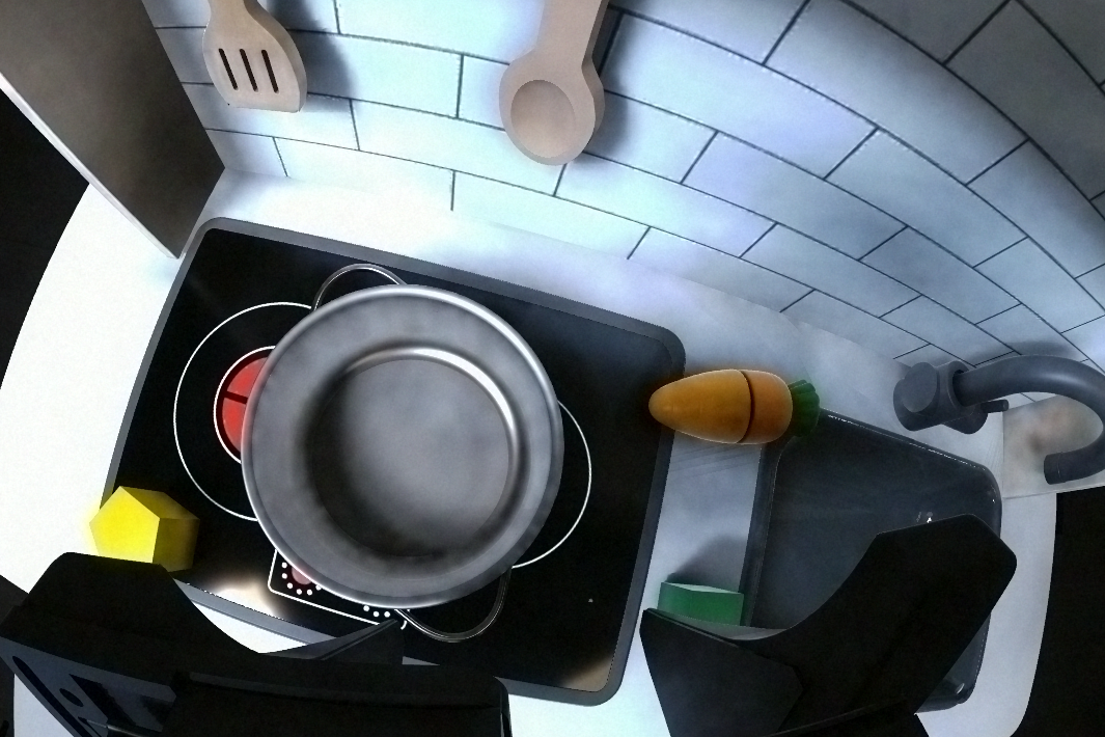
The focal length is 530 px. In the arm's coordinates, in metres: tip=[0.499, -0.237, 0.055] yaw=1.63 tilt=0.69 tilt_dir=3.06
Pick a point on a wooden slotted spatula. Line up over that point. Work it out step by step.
Wooden slotted spatula: pixel (239, 36)
Going straight down, the gripper lands at: (498, 592)
Offset right in the picture ≈ -0.099 m
Offset up in the picture ≈ 0.193 m
Picture right, in the arm's axes = (cos(yaw), sin(yaw)) = (cos(1.63), sin(1.63)) = (-0.059, 0.998)
Picture up, in the arm's axes = (-sin(yaw), cos(yaw)) = (-0.998, -0.059)
Move = offset right · picture right + offset up · picture up = -0.099 · (-0.059, 0.998) + 0.193 · (-0.998, -0.059) = (-0.187, -0.110) m
Target = tip + move = (0.499, -0.237) + (-0.187, -0.110) = (0.312, -0.347) m
Distance to move = √((-0.187)² + (-0.110)²) = 0.217 m
Lined up before the move (within 0.02 m)? 0.217 ≥ 0.02, so no
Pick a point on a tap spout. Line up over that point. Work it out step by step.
Tap spout: pixel (970, 387)
Going straight down, the gripper lands at: (498, 592)
Offset right in the picture ≈ 0.265 m
Offset up in the picture ≈ 0.080 m
Picture right, in the arm's axes = (cos(yaw), sin(yaw)) = (cos(1.63), sin(1.63)) = (-0.059, 0.998)
Picture up, in the arm's axes = (-sin(yaw), cos(yaw)) = (-0.998, -0.059)
Move = offset right · picture right + offset up · picture up = 0.265 · (-0.059, 0.998) + 0.080 · (-0.998, -0.059) = (-0.095, 0.260) m
Target = tip + move = (0.499, -0.237) + (-0.095, 0.260) = (0.404, 0.023) m
Distance to move = √((-0.095)² + 0.260²) = 0.277 m
Lined up before the move (within 0.02 m)? 0.277 ≥ 0.02, so no
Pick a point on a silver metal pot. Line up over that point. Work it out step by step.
Silver metal pot: pixel (376, 490)
Going straight down, the gripper lands at: (498, 592)
Offset right in the picture ≈ -0.054 m
Offset up in the picture ≈ 0.047 m
Picture right, in the arm's axes = (cos(yaw), sin(yaw)) = (cos(1.63), sin(1.63)) = (-0.059, 0.998)
Picture up, in the arm's axes = (-sin(yaw), cos(yaw)) = (-0.998, -0.059)
Move = offset right · picture right + offset up · picture up = -0.054 · (-0.059, 0.998) + 0.047 · (-0.998, -0.059) = (-0.044, -0.057) m
Target = tip + move = (0.499, -0.237) + (-0.044, -0.057) = (0.455, -0.294) m
Distance to move = √((-0.044)² + (-0.057)²) = 0.072 m
Lined up before the move (within 0.02 m)? 0.072 ≥ 0.02, so no
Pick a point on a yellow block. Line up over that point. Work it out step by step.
Yellow block: pixel (140, 521)
Going straight down, the gripper lands at: (498, 592)
Offset right in the picture ≈ -0.153 m
Offset up in the picture ≈ 0.030 m
Picture right, in the arm's axes = (cos(yaw), sin(yaw)) = (cos(1.63), sin(1.63)) = (-0.059, 0.998)
Picture up, in the arm's axes = (-sin(yaw), cos(yaw)) = (-0.998, -0.059)
Move = offset right · picture right + offset up · picture up = -0.153 · (-0.059, 0.998) + 0.030 · (-0.998, -0.059) = (-0.021, -0.154) m
Target = tip + move = (0.499, -0.237) + (-0.021, -0.154) = (0.478, -0.391) m
Distance to move = √((-0.021)² + (-0.154)²) = 0.155 m
Lined up before the move (within 0.02 m)? 0.155 ≥ 0.02, so no
